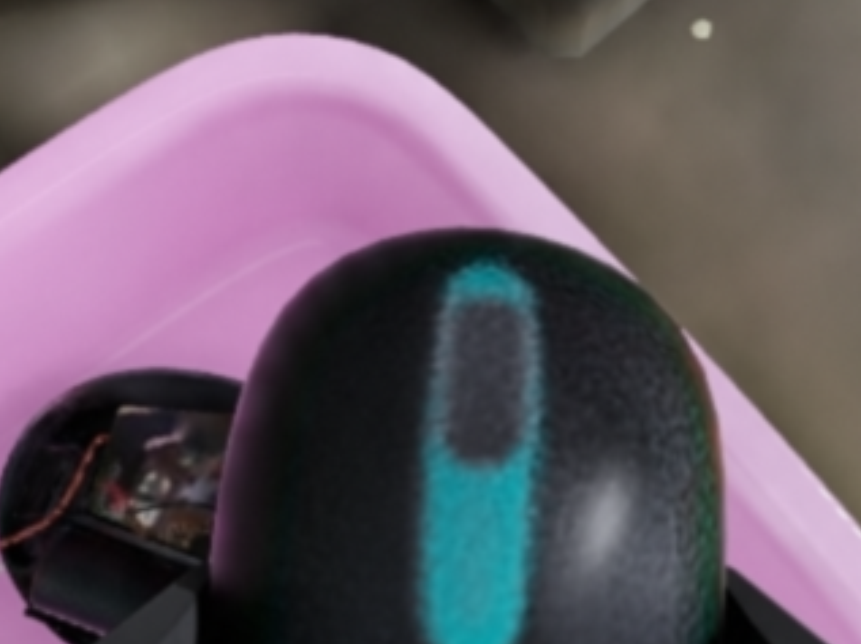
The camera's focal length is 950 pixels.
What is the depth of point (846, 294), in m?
0.198
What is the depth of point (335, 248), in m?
0.196
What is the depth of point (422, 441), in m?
0.086
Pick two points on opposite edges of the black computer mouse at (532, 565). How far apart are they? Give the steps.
Real size ≈ 5.1 cm
Endpoints: (211, 565), (725, 565)
Apparent size = 725 − 211 = 514 px
